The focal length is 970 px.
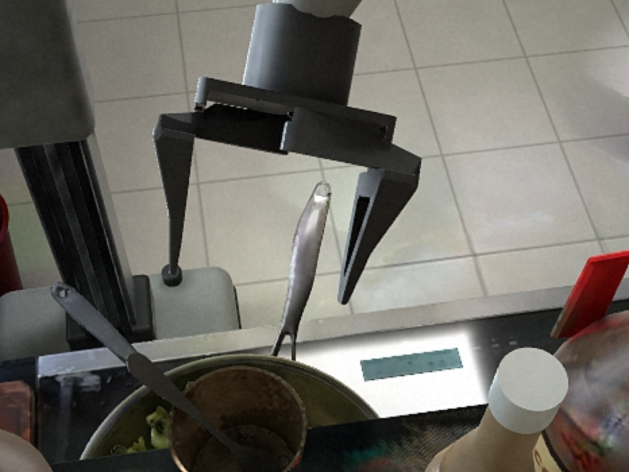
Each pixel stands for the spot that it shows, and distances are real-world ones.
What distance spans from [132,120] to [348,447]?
1.936m

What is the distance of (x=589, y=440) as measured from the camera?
1.480 ft

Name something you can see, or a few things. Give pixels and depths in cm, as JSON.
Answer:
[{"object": "metal spoon", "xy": [257, 464], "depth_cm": 57.6}]

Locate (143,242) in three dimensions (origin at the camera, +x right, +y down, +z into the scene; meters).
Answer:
(-0.391, 0.014, 2.222)

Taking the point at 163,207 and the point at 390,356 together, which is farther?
the point at 163,207

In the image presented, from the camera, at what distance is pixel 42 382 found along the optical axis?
1.160 m

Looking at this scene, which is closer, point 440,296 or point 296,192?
point 440,296

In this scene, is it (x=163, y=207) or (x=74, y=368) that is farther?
(x=163, y=207)

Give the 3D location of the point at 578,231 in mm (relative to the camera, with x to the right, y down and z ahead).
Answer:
(613, -11, 2263)

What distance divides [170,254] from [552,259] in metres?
1.821

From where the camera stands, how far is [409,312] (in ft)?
4.026

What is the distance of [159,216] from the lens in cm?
226.4

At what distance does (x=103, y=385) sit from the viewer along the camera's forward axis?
116.0 centimetres

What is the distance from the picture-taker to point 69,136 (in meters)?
1.155

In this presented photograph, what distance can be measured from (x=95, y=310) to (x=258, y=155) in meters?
1.396

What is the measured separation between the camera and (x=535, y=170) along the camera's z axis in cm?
236.5

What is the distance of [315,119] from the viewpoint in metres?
0.486

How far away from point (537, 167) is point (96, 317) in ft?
5.204
